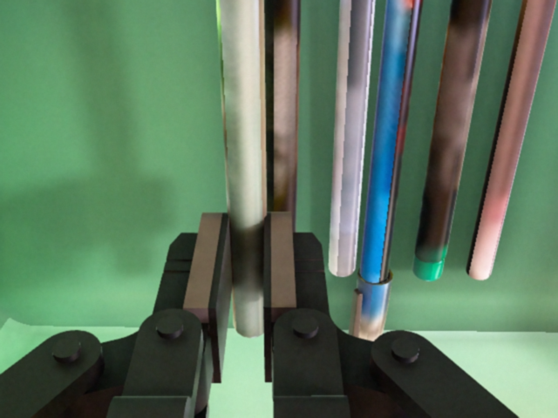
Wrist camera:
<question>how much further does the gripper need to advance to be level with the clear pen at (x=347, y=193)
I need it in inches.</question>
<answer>approx. 1.2 inches</answer>
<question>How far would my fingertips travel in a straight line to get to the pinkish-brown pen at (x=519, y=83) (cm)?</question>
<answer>approx. 8.3 centimeters</answer>
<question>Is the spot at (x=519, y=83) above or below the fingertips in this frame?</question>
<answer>above</answer>
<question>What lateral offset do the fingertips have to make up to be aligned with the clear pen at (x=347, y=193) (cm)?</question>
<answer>right 2.7 centimeters</answer>
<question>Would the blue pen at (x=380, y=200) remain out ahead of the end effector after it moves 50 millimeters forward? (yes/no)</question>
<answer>no</answer>
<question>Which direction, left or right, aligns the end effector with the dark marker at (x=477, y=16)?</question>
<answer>right</answer>
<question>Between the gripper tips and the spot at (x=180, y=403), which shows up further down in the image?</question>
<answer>the spot at (x=180, y=403)</answer>
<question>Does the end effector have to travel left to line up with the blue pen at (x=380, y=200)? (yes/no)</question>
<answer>no</answer>
